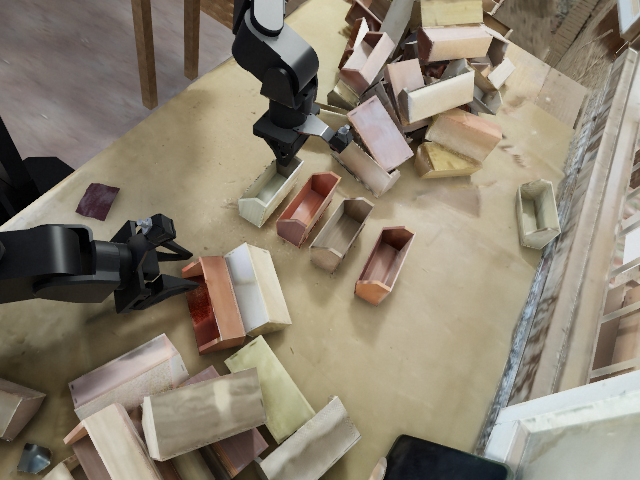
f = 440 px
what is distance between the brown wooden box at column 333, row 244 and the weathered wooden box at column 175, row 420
roughly 37.5 cm
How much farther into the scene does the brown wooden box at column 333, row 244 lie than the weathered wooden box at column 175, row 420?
roughly 28.4 cm
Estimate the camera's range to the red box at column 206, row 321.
roughly 60.9 cm
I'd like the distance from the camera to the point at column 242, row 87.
roughly 85.4 cm
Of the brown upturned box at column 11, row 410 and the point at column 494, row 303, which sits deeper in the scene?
the point at column 494, row 303
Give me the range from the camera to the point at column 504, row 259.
roughly 80.6 cm
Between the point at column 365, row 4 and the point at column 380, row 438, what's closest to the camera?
the point at column 380, row 438
